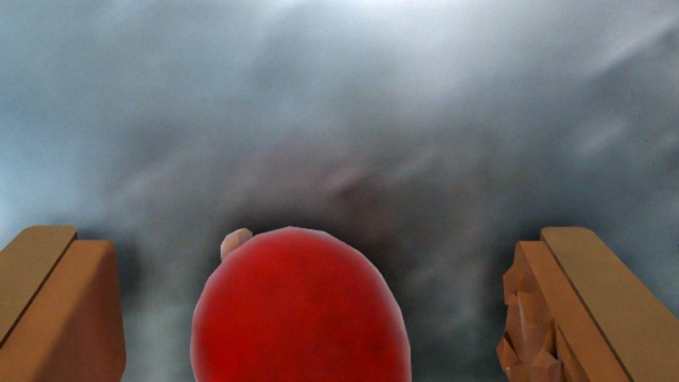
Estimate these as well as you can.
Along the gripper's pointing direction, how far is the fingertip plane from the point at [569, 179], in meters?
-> 0.006 m
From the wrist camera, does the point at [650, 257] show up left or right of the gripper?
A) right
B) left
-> A
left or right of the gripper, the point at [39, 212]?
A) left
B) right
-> A
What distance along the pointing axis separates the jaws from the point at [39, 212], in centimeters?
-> 0.6 cm
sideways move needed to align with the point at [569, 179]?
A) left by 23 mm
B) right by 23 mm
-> B
